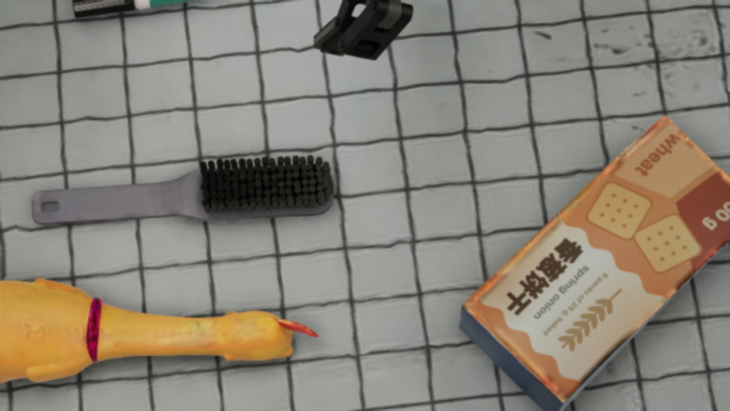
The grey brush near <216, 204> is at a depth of 5 ft.
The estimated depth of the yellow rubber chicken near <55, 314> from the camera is 5 ft.
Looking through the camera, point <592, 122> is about 5 ft away.
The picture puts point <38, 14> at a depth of 5 ft.
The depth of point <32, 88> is 5 ft.
